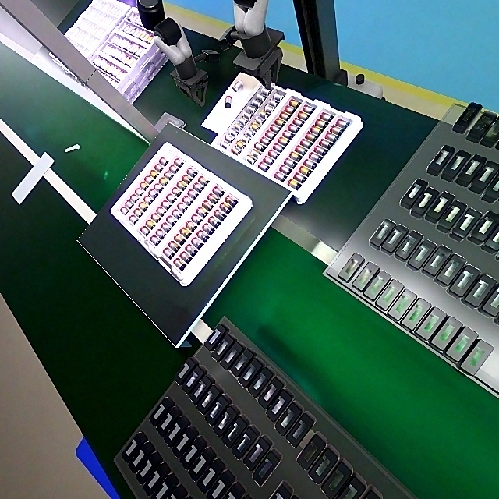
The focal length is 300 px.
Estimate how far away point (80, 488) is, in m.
1.563
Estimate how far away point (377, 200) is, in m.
0.721
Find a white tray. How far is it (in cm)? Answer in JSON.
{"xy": [334, 151], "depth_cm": 77.0}
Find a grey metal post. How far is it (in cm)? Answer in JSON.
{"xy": [136, 119], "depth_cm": 88.9}
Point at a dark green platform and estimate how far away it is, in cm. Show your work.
Location: (129, 256)
Opposite edges: (130, 298), (234, 158)
Apparent span = √((234 − 130)² + (298 − 158)²) = 174 px
True span ≈ 46.0 cm
Distance = focal length × true span / apparent span = 300 × 46.0 / 174 = 79.3 cm
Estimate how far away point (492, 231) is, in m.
0.597
